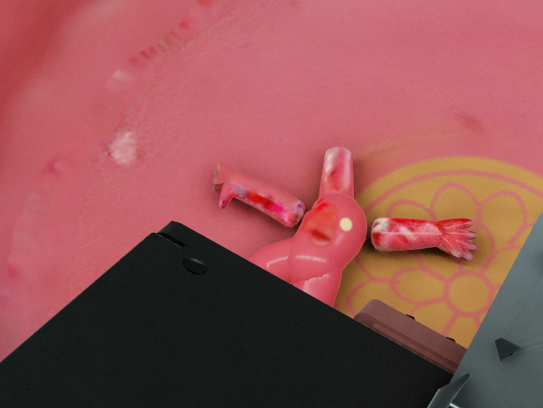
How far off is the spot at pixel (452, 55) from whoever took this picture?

55.6 centimeters.

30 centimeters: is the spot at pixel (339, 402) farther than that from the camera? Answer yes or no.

Yes.

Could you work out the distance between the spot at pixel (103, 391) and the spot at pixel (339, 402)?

4.1 centimeters.

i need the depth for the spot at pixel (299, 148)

54.4 centimeters.

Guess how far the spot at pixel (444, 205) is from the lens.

54.0 centimeters.

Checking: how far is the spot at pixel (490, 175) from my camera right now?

54.3 centimeters.

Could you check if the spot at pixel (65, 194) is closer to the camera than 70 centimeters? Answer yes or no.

Yes.

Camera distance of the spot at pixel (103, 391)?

36.2 centimeters.

